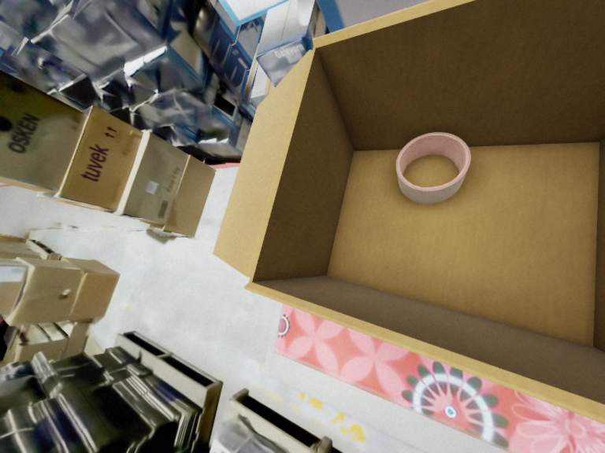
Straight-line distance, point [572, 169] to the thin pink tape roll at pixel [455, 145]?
5.0 in
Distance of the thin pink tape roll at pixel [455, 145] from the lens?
11.4 in
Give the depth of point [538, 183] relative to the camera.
10.6 in
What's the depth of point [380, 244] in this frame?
13.3 in
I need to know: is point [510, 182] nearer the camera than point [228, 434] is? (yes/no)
yes
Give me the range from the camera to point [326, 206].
12.8 in
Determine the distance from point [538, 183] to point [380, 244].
8.0 in
